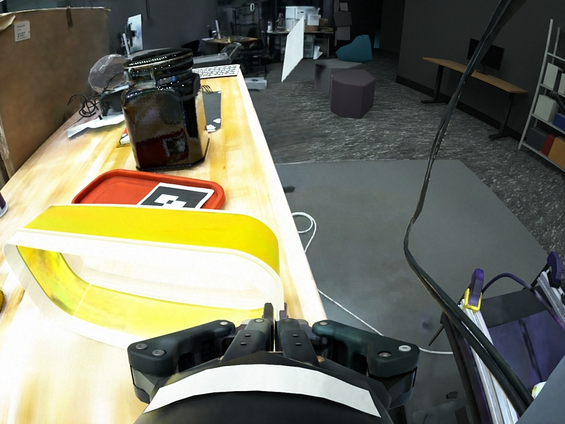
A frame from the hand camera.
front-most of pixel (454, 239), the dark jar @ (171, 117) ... the dark jar @ (171, 117)
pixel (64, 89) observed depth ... 66.8 cm
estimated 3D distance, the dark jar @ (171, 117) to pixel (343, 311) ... 120.6 cm
